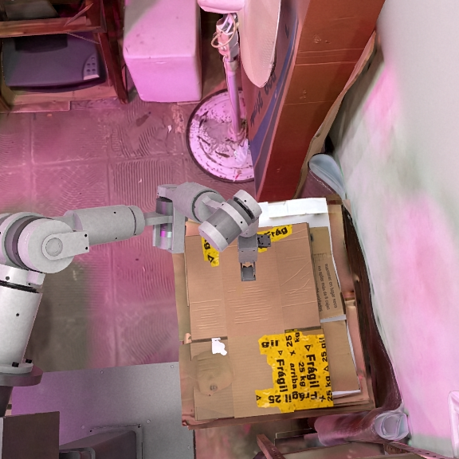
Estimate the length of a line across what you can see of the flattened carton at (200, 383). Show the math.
Actual size ≈ 14.1 cm
Endpoints: (180, 384), (231, 382)
Apparent size = √((231 − 180)² + (384 − 382)²) = 51 px
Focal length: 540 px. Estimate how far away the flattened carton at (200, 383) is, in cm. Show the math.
Depth = focal length × actual size ÷ apparent size = 540 × 14.1 ÷ 51 = 149.3 cm
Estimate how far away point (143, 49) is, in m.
2.277
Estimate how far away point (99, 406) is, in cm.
184.4
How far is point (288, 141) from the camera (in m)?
1.854
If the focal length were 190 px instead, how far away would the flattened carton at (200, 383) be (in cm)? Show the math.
Depth = focal length × actual size ÷ apparent size = 190 × 14.1 ÷ 51 = 52.5 cm
